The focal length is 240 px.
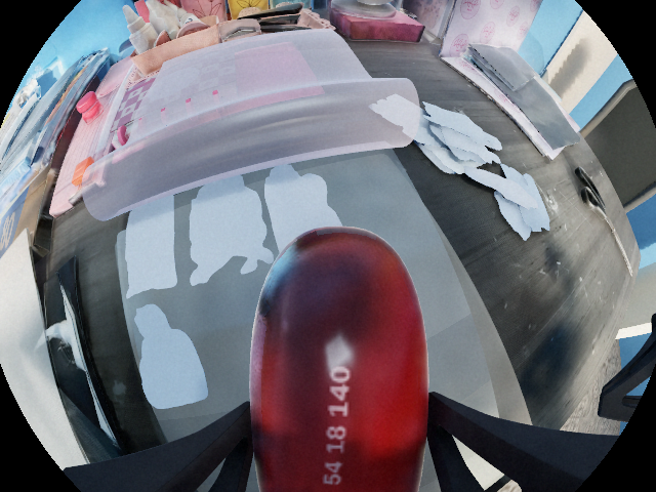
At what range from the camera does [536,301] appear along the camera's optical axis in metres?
0.141

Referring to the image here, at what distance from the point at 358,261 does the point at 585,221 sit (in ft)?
1.098

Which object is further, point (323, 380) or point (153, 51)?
point (153, 51)

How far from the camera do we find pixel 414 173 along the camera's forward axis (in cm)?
17.0

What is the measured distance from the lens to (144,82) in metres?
0.177

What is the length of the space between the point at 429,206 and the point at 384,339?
0.121 meters

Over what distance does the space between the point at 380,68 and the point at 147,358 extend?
34.9cm

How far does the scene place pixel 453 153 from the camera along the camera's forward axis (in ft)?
0.550

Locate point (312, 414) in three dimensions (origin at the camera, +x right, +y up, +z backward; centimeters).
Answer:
(-0.5, -5.2, -6.1)

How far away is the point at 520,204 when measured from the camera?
16.2 centimetres

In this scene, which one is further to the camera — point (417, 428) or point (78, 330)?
point (78, 330)

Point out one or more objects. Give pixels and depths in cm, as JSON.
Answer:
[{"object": "plastic sheet", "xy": [500, 373], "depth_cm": 11.7}, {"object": "black wrapper", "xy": [62, 303], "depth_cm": 10.8}, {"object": "red oval case", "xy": [314, 368], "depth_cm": 6.6}]

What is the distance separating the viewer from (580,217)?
178 mm

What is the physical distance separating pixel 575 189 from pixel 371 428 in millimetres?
374

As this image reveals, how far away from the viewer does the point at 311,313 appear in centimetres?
7.2

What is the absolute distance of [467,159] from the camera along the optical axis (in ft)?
0.556

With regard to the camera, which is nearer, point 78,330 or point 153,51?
point 78,330

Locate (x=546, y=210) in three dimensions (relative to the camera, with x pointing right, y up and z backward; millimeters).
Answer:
(226, 37, -173)
